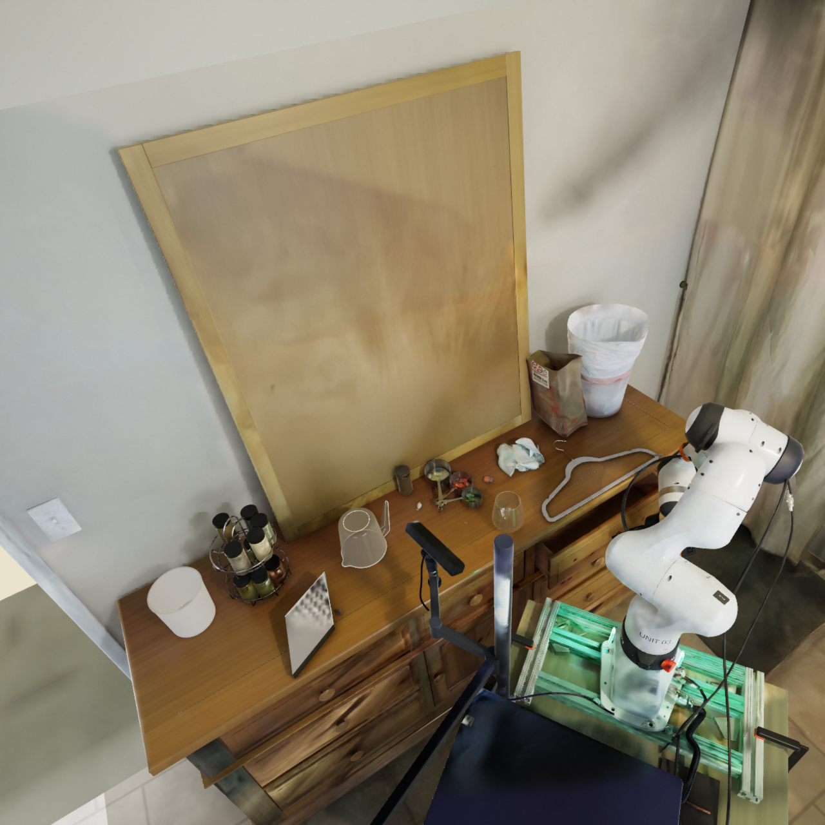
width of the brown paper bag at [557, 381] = 17 cm.
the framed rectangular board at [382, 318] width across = 90 cm.
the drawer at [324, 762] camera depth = 171 cm.
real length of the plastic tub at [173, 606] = 18 cm.
